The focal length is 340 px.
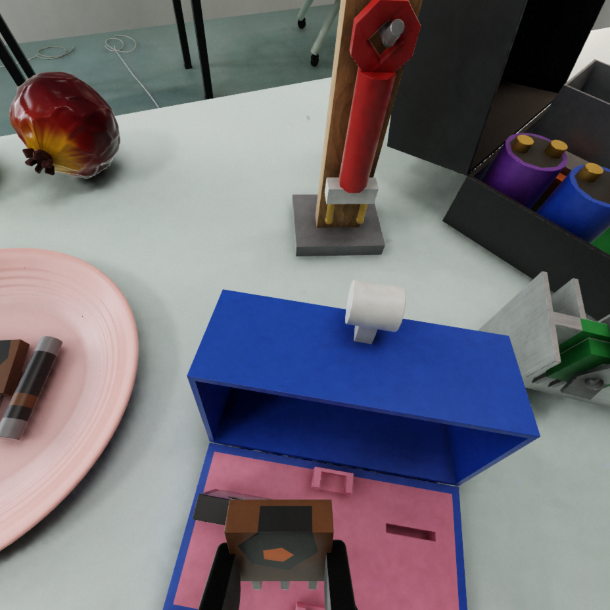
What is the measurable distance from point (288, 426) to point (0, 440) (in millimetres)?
165

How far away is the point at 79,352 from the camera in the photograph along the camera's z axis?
0.224 m

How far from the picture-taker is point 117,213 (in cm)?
29.6

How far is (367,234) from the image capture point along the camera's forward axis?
28.3 centimetres

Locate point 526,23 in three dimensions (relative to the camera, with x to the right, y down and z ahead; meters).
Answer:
(0.208, -0.264, 0.329)

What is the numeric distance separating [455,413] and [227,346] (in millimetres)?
94

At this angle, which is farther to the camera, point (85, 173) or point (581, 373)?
point (85, 173)

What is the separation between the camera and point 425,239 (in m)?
0.302

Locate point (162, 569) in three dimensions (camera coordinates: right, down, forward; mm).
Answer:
(-73, 135, 172)

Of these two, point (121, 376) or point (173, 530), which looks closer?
point (173, 530)

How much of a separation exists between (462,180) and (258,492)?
33.3 cm

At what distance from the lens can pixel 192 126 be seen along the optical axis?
0.366 meters

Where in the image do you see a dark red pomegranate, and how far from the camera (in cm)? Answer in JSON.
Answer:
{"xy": [89, 144], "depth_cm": 27.2}

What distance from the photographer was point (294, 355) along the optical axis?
143mm

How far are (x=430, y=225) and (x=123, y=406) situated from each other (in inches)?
10.92

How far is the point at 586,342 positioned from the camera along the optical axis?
17.6 centimetres

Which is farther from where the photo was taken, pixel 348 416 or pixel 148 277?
pixel 148 277

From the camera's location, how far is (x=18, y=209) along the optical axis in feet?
0.955
